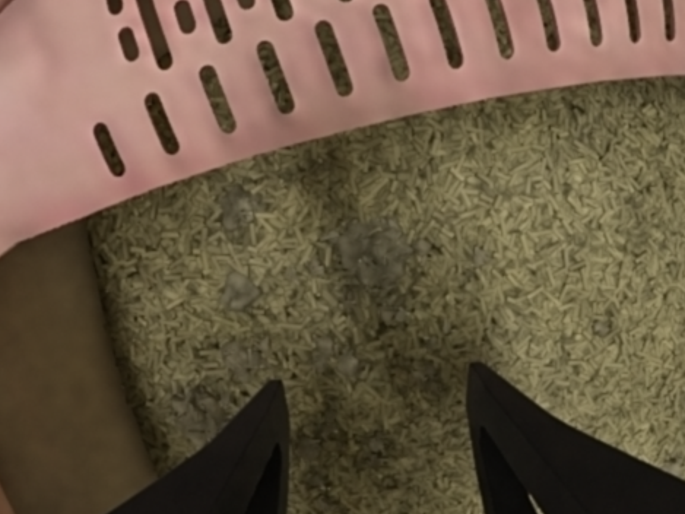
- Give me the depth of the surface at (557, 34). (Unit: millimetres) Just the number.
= 106
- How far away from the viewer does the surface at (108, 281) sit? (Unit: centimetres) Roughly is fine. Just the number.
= 18
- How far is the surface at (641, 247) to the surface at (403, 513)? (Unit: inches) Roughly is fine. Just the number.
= 6
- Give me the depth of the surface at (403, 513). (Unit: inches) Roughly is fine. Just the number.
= 8
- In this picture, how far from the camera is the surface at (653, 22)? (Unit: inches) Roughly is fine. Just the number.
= 4
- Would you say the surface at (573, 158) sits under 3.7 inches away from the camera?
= Nope
